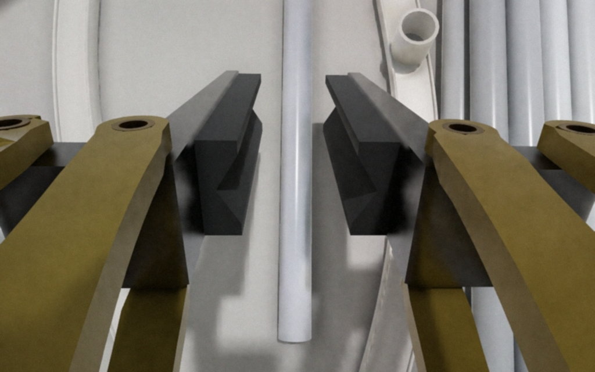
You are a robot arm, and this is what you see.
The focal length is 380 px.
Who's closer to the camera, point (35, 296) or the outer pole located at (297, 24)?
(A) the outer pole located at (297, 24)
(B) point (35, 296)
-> (B) point (35, 296)
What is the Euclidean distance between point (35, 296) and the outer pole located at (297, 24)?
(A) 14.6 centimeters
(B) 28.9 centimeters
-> (A) 14.6 centimeters
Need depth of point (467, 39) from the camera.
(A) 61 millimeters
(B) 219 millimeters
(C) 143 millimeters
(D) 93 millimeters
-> (C) 143 millimeters
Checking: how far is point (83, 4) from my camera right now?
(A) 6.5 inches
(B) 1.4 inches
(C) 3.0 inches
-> (A) 6.5 inches
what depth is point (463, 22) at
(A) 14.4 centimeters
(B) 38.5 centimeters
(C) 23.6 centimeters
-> (A) 14.4 centimeters
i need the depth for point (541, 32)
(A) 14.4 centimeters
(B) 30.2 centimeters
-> (A) 14.4 centimeters
